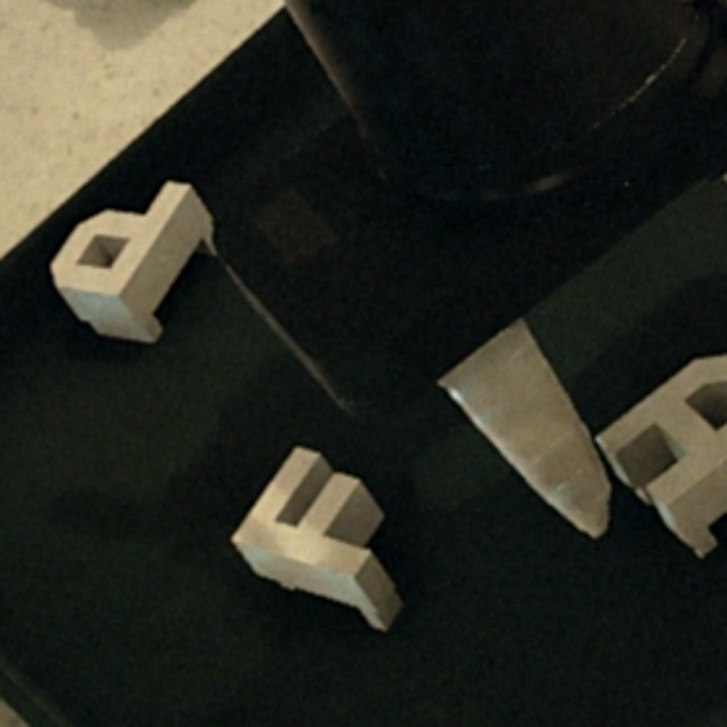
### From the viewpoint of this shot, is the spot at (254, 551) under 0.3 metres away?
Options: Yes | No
No

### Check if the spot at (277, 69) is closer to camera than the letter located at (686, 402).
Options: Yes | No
No

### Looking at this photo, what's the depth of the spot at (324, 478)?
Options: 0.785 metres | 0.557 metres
0.557 metres

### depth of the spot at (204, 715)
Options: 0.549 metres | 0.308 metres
0.549 metres

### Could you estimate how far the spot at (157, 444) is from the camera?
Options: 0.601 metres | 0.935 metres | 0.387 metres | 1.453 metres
0.601 metres

